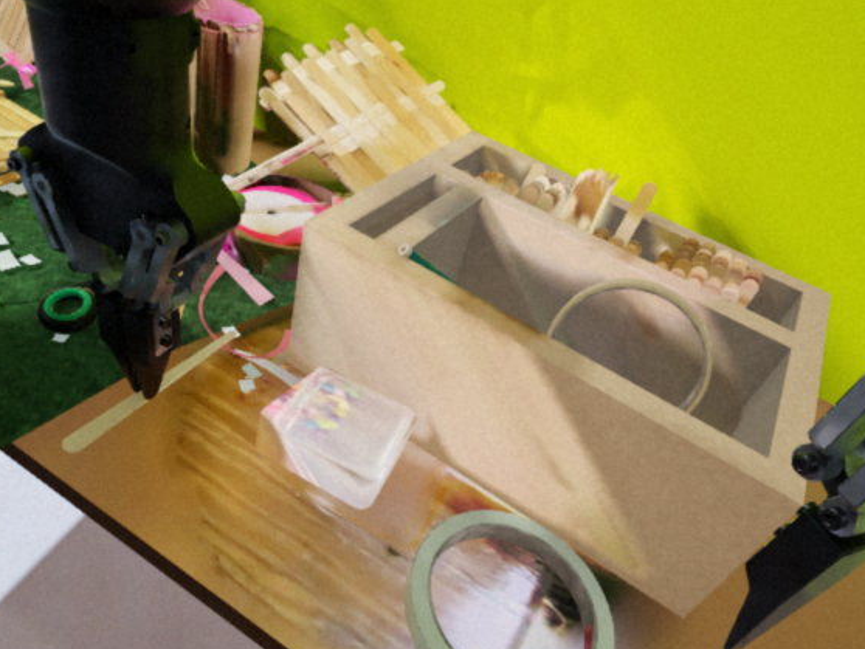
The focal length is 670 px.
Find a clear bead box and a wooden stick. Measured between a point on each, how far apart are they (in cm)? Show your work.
Clear bead box: pixel (348, 449), depth ≈ 33.0 cm
Wooden stick: pixel (115, 412), depth ≈ 31.2 cm
Difference across the image ≈ 11.0 cm
Depth difference = 33.0 − 31.2 = 1.8 cm
Straight-line distance = √(difference across the image² + depth difference²) = √(11.0² + 1.8²) = 11.1 cm
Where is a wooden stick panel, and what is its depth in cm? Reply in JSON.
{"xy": [355, 110], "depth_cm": 49.7}
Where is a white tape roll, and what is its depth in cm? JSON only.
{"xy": [434, 648], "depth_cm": 27.9}
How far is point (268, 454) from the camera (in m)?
0.342
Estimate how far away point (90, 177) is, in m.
0.246
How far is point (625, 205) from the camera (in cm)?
43.7
